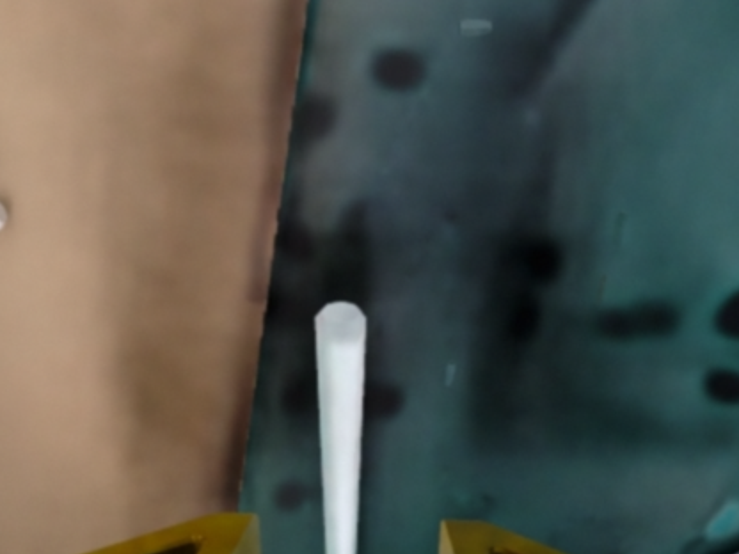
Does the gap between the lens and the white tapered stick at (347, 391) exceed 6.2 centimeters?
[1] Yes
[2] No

[1] Yes

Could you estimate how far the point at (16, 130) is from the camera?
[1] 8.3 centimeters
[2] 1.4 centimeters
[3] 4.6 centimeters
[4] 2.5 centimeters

[1] 8.3 centimeters

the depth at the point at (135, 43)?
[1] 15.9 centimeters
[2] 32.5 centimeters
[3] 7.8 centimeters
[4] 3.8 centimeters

[3] 7.8 centimeters

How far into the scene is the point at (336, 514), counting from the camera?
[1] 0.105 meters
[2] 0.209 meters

[1] 0.105 meters

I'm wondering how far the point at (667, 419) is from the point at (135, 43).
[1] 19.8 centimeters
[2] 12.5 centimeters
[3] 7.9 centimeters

[3] 7.9 centimeters

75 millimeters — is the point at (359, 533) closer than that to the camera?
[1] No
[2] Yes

[1] No

